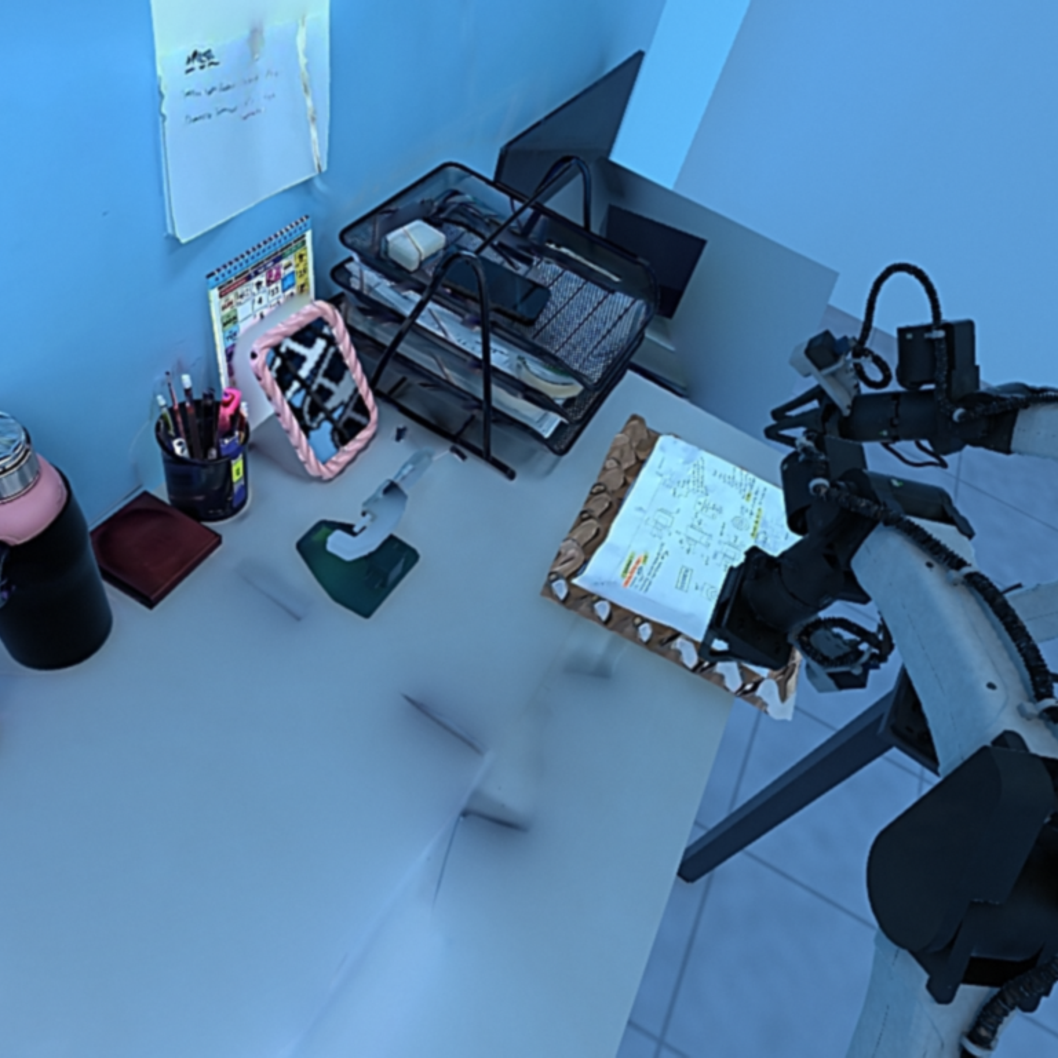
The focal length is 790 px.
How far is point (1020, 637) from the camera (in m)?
0.436
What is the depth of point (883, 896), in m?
0.435
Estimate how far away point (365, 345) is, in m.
0.999
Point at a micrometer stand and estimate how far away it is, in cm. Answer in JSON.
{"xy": [349, 550], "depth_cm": 78.0}
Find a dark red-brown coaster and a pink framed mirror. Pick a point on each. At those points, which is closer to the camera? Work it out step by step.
Dark red-brown coaster: at (149, 561), depth: about 78.0 cm
Pink framed mirror: at (321, 385), depth: about 89.9 cm
Comparison: 78.0 < 89.9
Closer: dark red-brown coaster
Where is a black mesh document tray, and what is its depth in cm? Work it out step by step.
Pixel: (558, 342)
Opposite edges: (416, 180), (579, 436)
Size in the image = sqrt((579 - 416)^2 + (436 - 180)^2) = 303 px
True size: about 38.5 cm
Distance from the camera = focal length * true size / size in the image = 790 * 38.5 / 303 = 100.4 cm
